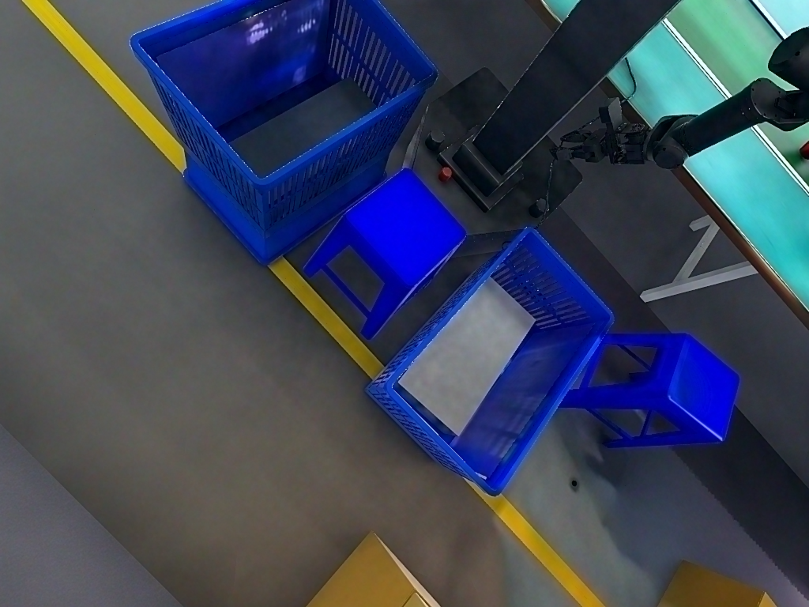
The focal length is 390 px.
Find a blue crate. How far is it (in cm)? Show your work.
Pixel: (214, 75)
Endpoints: (183, 148), (384, 8)
Size in the image = sqrt((384 - 183)**2 + (148 - 8)**2) = 245 px
Real size ~ 67.4 cm
Depth = focal length * real size / size in the image = 390 * 67.4 / 245 = 107.3 cm
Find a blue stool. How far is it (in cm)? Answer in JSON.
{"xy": [701, 416], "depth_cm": 119.0}
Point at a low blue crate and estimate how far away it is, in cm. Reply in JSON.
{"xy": [363, 186], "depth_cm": 146.6}
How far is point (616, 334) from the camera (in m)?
1.493
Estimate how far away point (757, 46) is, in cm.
134.2
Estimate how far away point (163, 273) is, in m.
1.243
